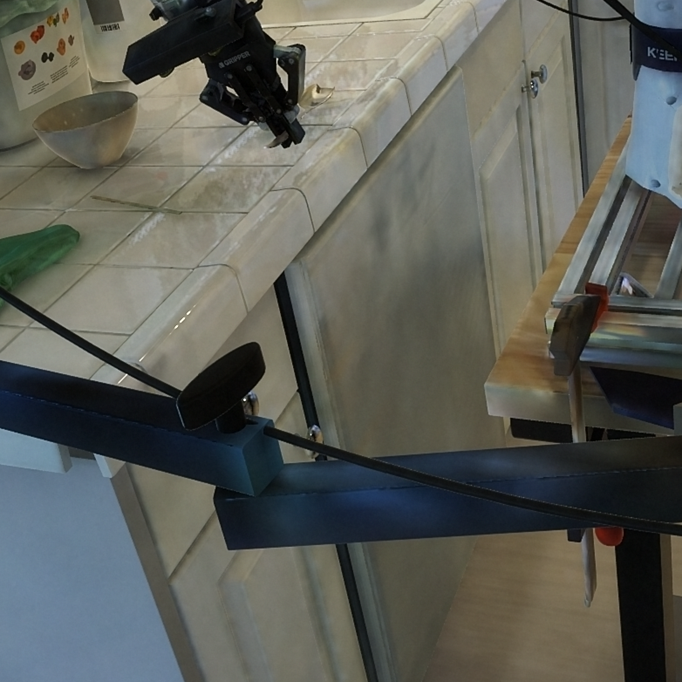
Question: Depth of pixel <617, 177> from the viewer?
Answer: Close to 966 millimeters.

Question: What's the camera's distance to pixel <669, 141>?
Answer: It's 869 millimeters away.

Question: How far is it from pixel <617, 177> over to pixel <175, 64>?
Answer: Around 429 millimeters.

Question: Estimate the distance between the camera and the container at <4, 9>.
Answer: It's about 1251 millimeters away.

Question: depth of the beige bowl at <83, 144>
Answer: About 1188 millimeters.

